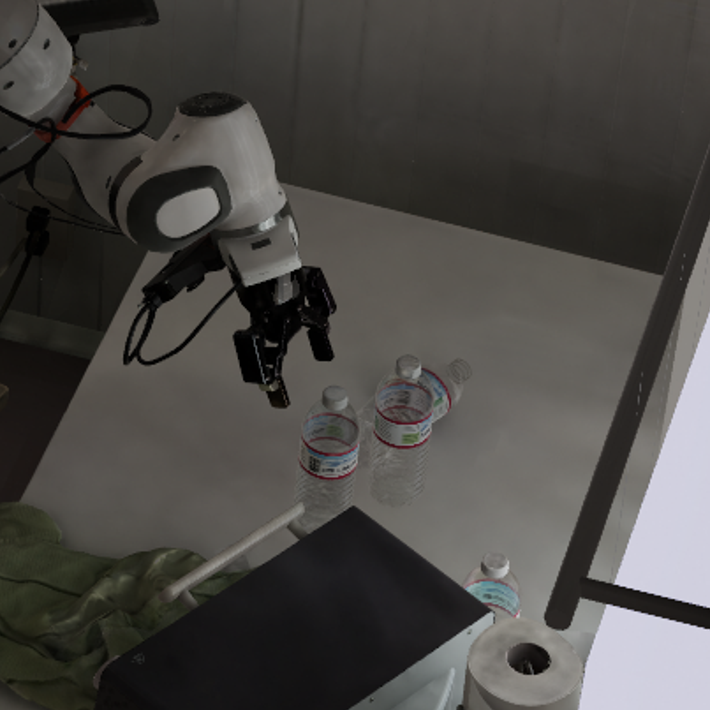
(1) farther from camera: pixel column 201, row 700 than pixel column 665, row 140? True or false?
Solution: False.
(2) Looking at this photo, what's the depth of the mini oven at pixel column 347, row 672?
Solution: 421 centimeters.
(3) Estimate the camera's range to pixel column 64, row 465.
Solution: 469 centimeters.
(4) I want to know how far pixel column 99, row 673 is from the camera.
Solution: 423 centimeters.
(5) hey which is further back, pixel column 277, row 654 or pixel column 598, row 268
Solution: Pixel column 598, row 268.
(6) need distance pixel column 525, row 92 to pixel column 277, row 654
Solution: 143 centimeters.
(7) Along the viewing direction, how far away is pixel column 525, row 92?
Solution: 547 centimeters.
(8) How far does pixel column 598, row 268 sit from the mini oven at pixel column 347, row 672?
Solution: 95 centimeters.
